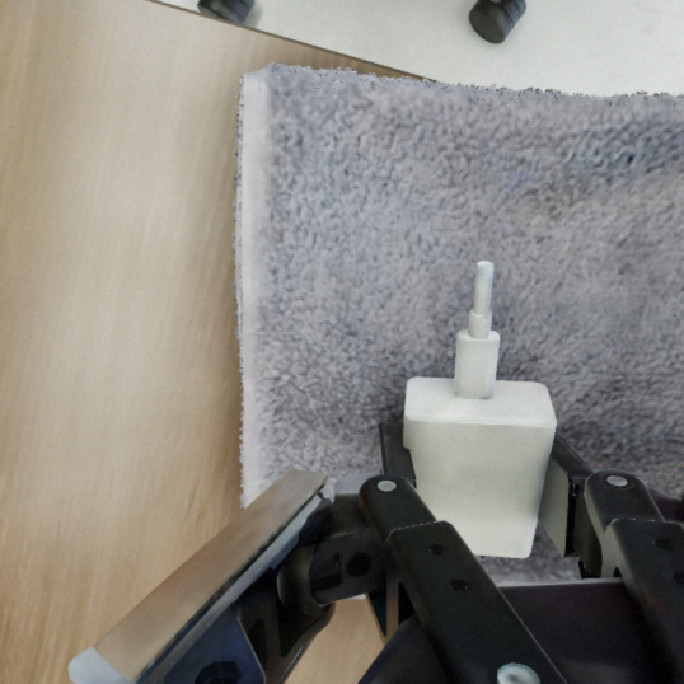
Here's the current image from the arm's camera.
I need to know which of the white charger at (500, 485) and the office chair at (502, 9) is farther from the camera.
office chair
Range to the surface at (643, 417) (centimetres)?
17.6
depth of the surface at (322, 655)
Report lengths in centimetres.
20.5
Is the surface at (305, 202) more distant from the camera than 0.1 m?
yes
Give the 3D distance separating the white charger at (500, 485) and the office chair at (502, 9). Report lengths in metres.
0.831
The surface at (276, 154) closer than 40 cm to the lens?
yes
